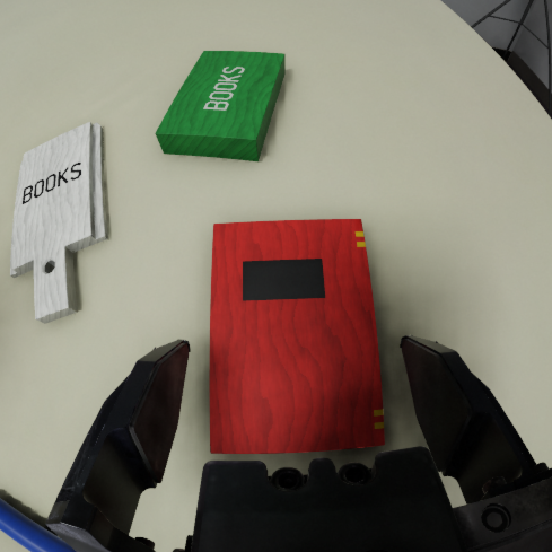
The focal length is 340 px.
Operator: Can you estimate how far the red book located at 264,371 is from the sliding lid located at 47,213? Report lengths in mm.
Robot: 150 mm
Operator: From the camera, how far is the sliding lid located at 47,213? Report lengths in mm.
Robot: 163 mm
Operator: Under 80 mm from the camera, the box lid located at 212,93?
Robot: no
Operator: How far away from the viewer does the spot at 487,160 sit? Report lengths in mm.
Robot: 184 mm
